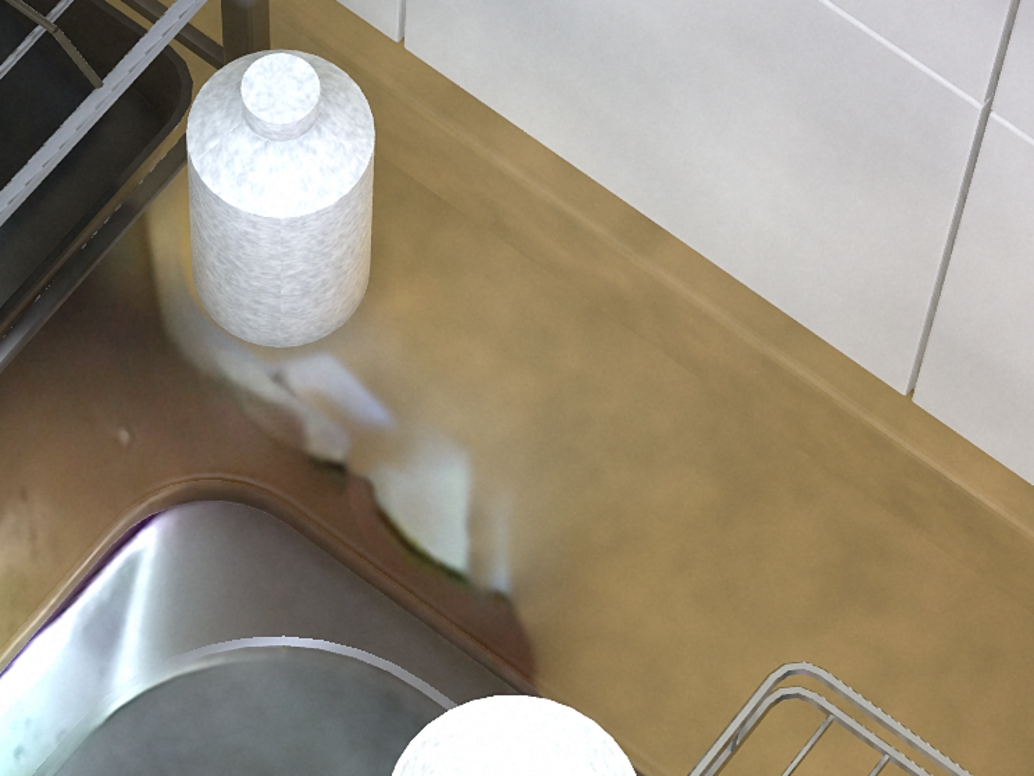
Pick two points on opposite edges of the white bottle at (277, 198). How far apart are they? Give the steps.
True size ≈ 5.7 cm
Endpoints: (189, 198), (372, 198)
Size in pixels = 372 - 189 = 183 px
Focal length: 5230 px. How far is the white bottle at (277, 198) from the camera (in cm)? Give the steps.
Depth = focal length * true size / size in pixels = 5230 * 5.7 / 183 = 162.9 cm
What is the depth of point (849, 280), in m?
1.590
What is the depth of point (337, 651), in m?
1.678
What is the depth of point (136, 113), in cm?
172.0
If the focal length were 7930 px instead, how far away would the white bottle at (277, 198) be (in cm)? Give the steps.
Depth = focal length * true size / size in pixels = 7930 * 5.7 / 183 = 247.0 cm
